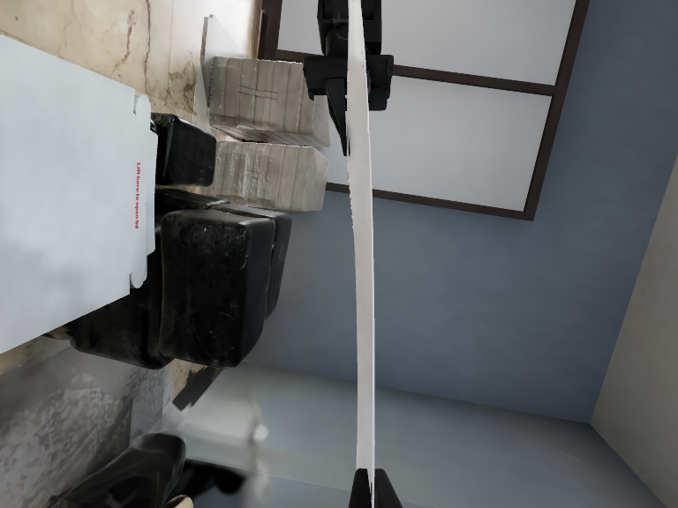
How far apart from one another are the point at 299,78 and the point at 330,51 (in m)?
1.60

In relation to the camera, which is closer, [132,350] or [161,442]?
[132,350]

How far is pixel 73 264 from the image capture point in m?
0.53

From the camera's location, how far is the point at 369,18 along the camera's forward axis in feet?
1.37

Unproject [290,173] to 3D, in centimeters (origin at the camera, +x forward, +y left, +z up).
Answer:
(195.0, 26.7, 44.1)

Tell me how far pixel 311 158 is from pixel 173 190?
2.746ft

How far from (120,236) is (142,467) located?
1.27 meters

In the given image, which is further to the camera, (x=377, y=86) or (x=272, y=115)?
(x=272, y=115)

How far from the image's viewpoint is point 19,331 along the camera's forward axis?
0.46 metres

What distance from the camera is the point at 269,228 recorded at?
1004mm

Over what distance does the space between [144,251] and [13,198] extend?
0.28m

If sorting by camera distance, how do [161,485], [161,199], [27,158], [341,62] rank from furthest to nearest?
1. [161,485]
2. [161,199]
3. [27,158]
4. [341,62]

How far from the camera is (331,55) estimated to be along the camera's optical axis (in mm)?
397

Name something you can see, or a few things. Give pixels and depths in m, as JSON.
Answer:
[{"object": "wrapped pack", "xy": [206, 286], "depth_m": 0.847}]

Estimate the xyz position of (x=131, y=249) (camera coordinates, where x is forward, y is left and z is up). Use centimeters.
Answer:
(66.1, 38.5, 0.9)

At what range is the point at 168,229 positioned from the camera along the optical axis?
849mm

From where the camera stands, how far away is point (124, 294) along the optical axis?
0.66m

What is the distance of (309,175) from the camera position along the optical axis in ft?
6.41
